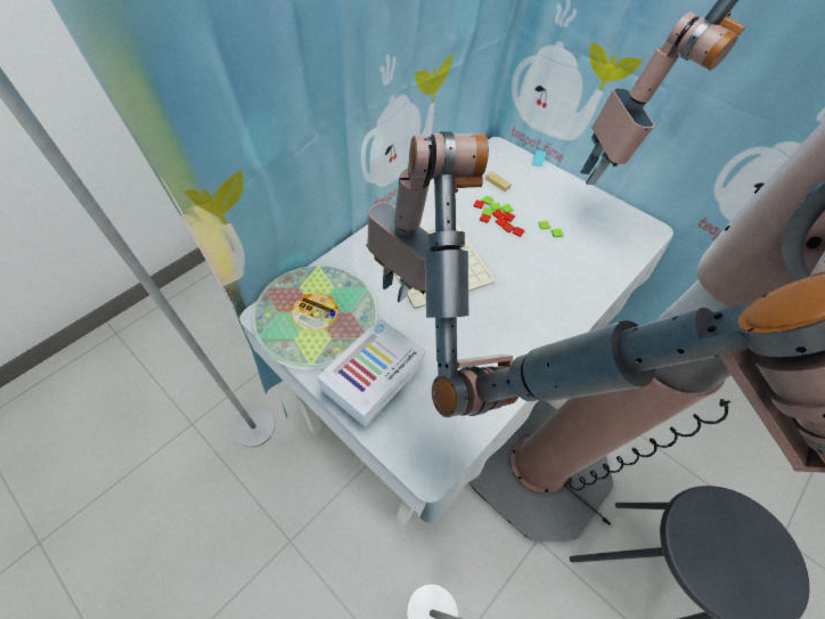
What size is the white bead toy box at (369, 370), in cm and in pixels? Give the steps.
Actual size ≈ 19.5 cm
Opposite edges: (338, 404), (403, 335)
Apparent size = √((403 - 338)² + (404 - 335)²) = 95 px
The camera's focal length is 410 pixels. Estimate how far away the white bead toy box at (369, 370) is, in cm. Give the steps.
Depth = focal length · actual size / apparent size = 410 · 19.5 / 95 = 84.2 cm
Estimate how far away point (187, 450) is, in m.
1.536
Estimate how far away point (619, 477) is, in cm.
150.2
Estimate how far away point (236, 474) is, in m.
1.494
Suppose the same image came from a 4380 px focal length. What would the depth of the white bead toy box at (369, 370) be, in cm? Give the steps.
Depth = focal length · actual size / apparent size = 4380 · 19.5 / 95 = 899.1 cm
